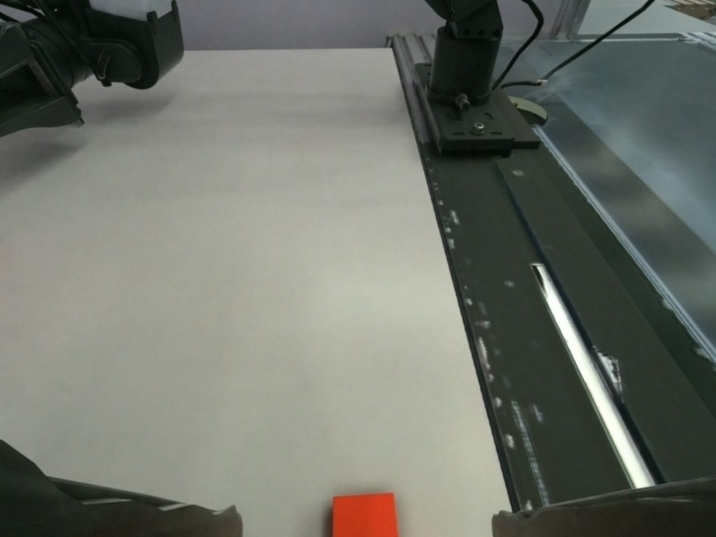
What depth would a depth sensor at the camera report for point (x=331, y=250)? Reply in plain English. That's 25.3 cm.
I'd like to know which is nearer the camera: point (x=632, y=70) or point (x=36, y=137). Reply in plain English. I'd say point (x=36, y=137).
Please report how much more distance separates the camera from point (x=125, y=18) than from point (x=582, y=204). Reply in plain English. Point (x=125, y=18) is 4.2 cm farther back.
